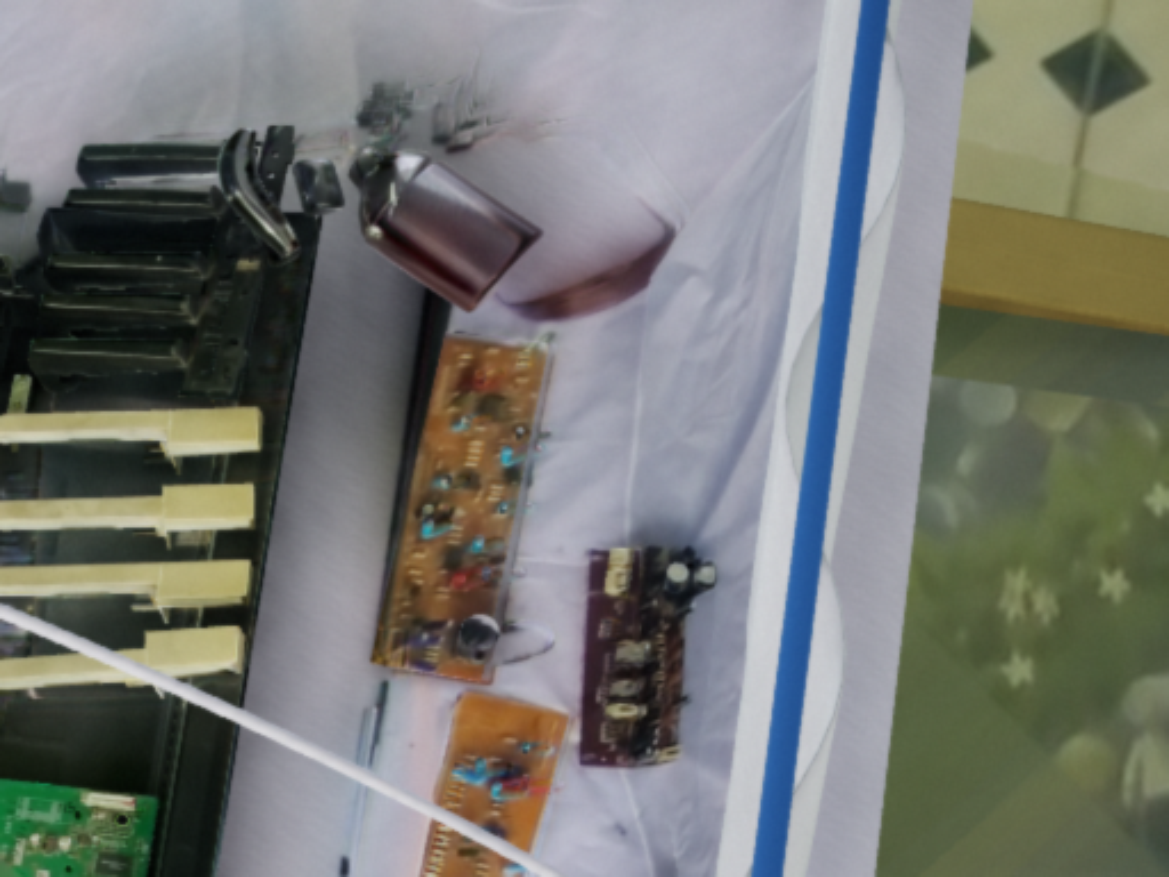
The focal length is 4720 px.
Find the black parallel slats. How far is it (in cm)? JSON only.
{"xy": [204, 158], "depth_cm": 254.1}
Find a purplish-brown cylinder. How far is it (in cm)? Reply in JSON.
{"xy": [432, 213], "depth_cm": 251.2}
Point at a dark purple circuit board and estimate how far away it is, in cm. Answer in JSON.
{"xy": [606, 743], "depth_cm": 244.7}
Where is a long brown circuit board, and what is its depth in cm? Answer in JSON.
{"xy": [457, 515], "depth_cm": 250.5}
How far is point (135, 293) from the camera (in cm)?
256.7
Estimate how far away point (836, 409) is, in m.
1.228
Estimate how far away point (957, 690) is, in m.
3.115
